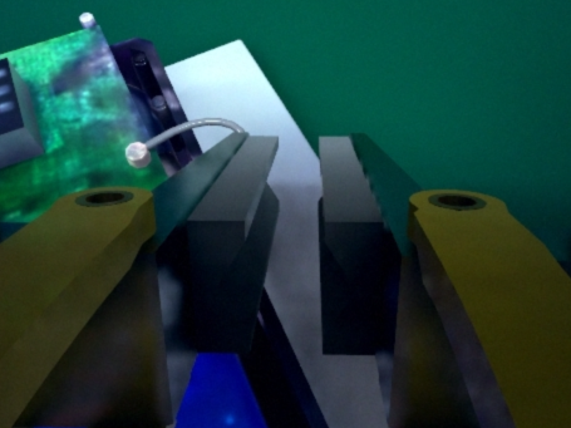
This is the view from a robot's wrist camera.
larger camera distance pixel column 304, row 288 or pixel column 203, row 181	Pixel column 304, row 288.
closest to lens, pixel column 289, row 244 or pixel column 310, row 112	Pixel column 289, row 244.
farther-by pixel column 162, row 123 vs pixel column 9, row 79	3.4 centimeters.
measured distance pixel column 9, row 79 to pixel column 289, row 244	8.7 centimeters.
